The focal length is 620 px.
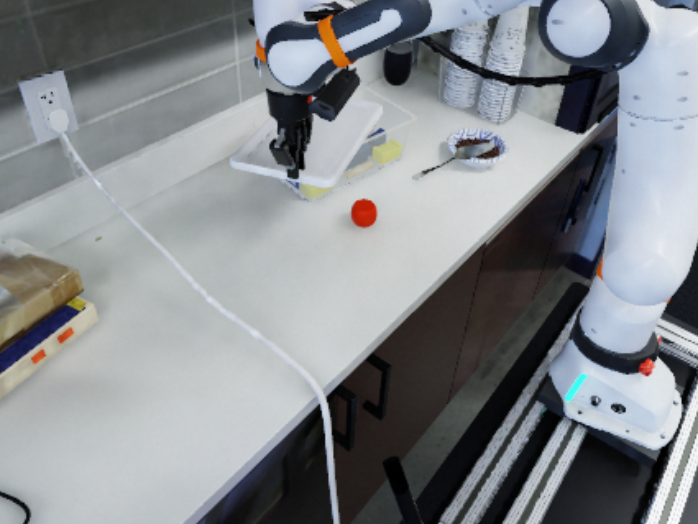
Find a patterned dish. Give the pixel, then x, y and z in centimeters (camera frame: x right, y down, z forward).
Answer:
[501,153], at (36.8, -26.0, 144.3)

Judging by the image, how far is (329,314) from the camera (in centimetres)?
110.1

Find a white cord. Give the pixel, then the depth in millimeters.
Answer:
(61,115), 1091 millimeters

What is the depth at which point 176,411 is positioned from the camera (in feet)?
3.139

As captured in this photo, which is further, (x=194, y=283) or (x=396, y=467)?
(x=194, y=283)

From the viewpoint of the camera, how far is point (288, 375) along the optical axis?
1006 millimetres

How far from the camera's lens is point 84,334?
1058mm

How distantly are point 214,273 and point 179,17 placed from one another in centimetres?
48.9

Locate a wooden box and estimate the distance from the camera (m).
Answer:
(51,339), 1.004 m

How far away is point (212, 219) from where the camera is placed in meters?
1.278

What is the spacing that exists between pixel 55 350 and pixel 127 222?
0.325 m

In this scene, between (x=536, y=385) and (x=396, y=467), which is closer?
(x=396, y=467)

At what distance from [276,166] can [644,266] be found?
2.221ft

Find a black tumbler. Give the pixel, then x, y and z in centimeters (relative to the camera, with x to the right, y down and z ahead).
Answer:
(399, 74), at (14.4, -52.1, 168.9)

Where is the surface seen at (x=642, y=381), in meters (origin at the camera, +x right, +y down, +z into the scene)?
(0.461, 0.189, 0.933)

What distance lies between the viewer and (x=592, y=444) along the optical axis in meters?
1.025

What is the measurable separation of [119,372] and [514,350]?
1547mm

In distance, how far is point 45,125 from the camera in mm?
1082

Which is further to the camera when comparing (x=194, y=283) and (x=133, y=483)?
(x=194, y=283)

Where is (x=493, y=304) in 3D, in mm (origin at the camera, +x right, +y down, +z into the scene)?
(429, 127, 1795)

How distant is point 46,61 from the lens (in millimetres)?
1038
